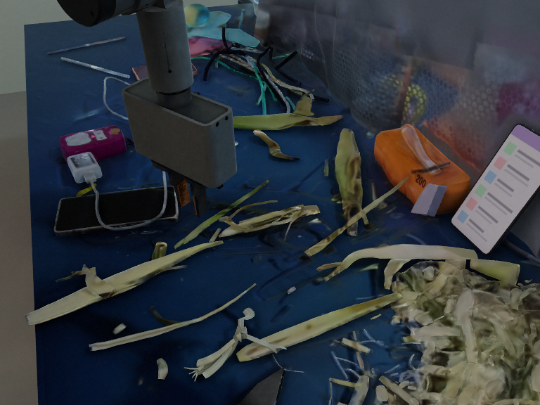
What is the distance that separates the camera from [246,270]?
620 mm

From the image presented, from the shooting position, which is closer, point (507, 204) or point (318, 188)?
point (507, 204)

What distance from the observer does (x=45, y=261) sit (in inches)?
24.55

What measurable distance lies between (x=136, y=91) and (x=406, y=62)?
0.462 m

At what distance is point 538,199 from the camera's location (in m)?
0.631

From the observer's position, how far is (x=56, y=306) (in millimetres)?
552

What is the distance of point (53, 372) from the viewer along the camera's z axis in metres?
0.500

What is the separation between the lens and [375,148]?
2.624 feet

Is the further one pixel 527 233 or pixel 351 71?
pixel 351 71

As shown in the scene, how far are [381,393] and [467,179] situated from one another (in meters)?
0.338

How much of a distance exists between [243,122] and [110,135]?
0.234 metres

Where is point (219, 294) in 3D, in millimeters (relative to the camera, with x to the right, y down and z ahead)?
(-62, 111, 587)

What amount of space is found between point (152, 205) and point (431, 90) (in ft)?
1.573

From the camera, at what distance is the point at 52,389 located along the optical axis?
0.484 meters

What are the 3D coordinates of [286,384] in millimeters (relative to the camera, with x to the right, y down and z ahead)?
(17, 186, 494)

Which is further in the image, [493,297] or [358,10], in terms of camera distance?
[358,10]

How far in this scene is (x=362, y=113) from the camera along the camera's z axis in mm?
901
